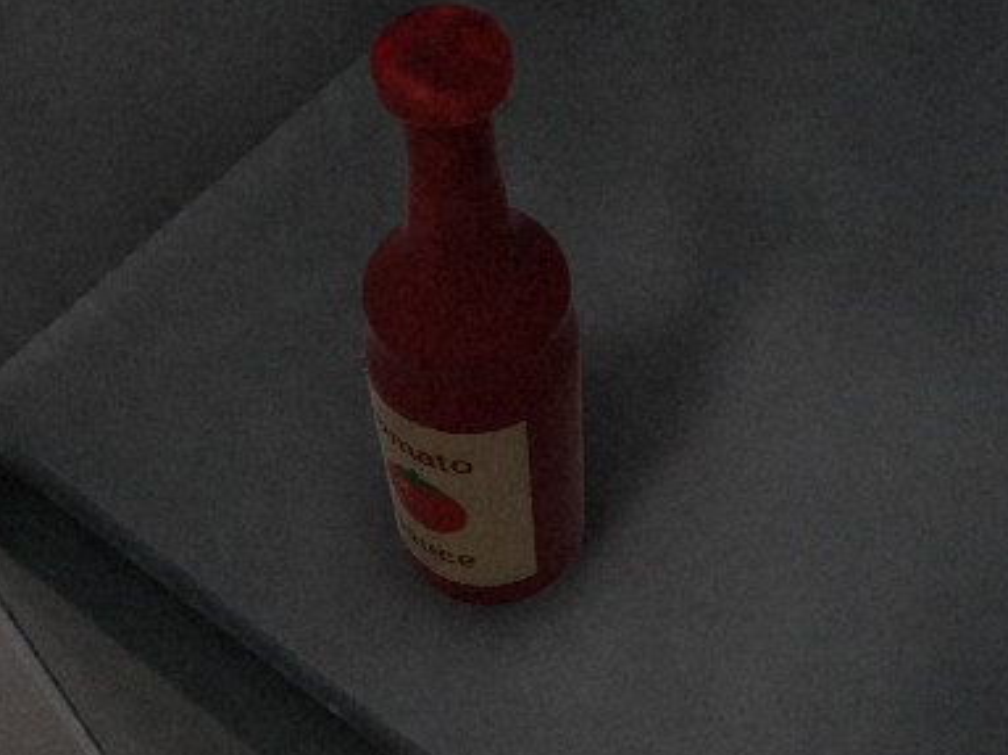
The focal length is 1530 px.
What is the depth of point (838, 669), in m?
0.244
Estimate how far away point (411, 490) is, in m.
0.228
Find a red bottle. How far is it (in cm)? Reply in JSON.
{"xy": [459, 259], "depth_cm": 19.4}
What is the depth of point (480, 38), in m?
0.176
